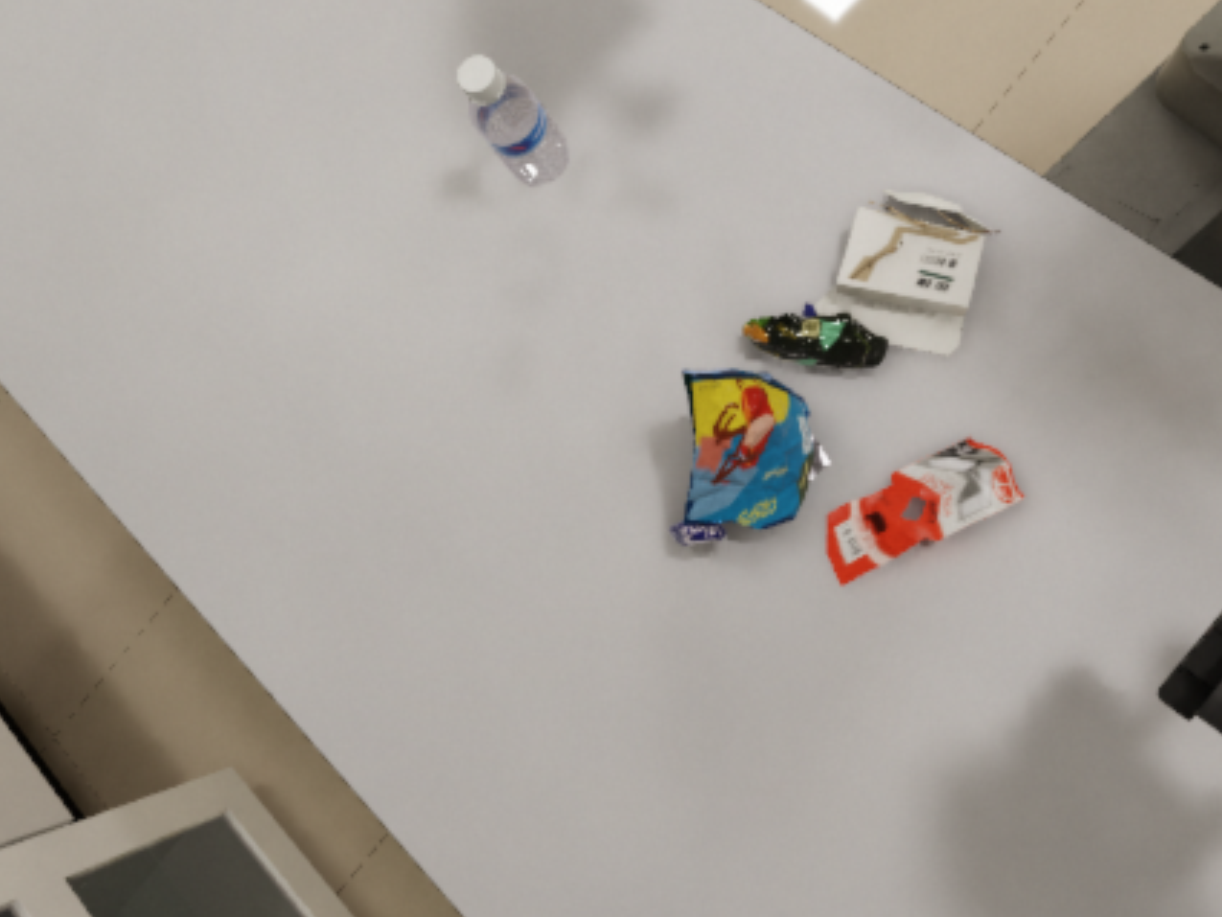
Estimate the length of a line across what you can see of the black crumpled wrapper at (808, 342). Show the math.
Physical size: about 10.8 cm
Edge pixels: (751, 342), (888, 342)
Apparent size = 888 - 751 = 137 px
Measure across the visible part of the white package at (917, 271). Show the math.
Physical size: about 10.0 cm
Edge pixels: (845, 249), (971, 288)
Apparent size = sqrt((971 - 845)^2 + (288 - 249)^2) = 132 px
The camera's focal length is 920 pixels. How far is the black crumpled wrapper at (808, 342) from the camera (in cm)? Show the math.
Distance from the camera = focal length * physical size / apparent size = 920 * 10.8 / 137 = 72.5 cm
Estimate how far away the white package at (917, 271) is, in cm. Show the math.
Distance from the camera = focal length * physical size / apparent size = 920 * 10.0 / 132 = 69.7 cm
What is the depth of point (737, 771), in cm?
72.1
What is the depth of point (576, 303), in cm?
82.8
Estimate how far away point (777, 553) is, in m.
0.745
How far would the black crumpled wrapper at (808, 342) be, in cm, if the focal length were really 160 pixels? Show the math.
Distance from the camera = focal length * physical size / apparent size = 160 * 10.8 / 137 = 12.6 cm
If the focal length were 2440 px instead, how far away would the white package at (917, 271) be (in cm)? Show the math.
Distance from the camera = focal length * physical size / apparent size = 2440 * 10.0 / 132 = 184.8 cm
